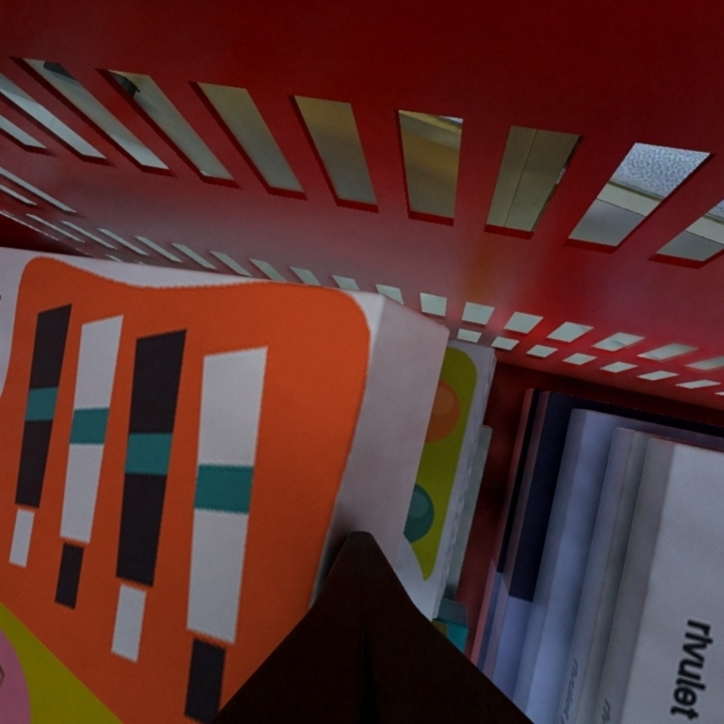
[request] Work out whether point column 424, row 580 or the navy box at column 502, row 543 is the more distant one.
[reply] navy box at column 502, row 543
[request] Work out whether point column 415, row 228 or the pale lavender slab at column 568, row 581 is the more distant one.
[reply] pale lavender slab at column 568, row 581
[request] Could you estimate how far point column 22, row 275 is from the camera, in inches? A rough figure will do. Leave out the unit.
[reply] 7
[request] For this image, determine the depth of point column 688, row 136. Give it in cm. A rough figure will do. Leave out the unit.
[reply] 7
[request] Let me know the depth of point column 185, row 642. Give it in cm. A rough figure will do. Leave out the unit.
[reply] 12
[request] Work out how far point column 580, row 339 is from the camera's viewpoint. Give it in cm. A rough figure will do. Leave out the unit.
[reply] 19
